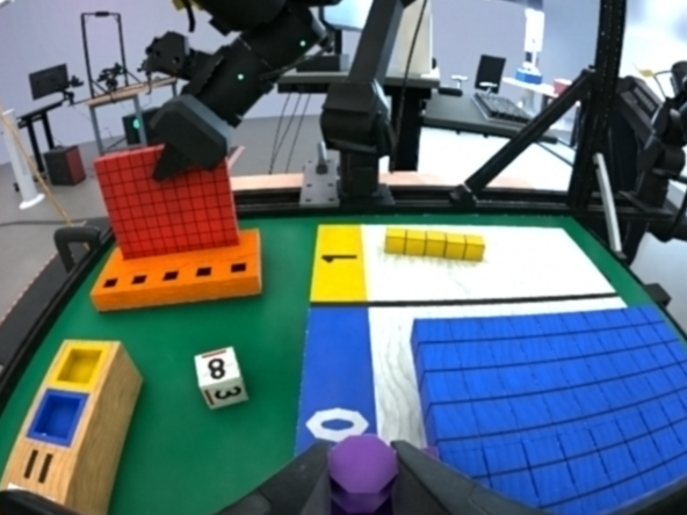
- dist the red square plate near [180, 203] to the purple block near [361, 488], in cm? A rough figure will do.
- I'd say 33 cm.
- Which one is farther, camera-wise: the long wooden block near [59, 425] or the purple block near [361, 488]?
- That would be the long wooden block.
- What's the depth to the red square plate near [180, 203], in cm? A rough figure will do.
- Approximately 34 cm.
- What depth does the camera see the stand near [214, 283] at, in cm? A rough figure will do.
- Its depth is about 33 cm.
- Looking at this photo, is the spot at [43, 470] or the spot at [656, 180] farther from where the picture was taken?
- Probably the spot at [656, 180].
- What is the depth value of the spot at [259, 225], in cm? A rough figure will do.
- Its depth is about 47 cm.
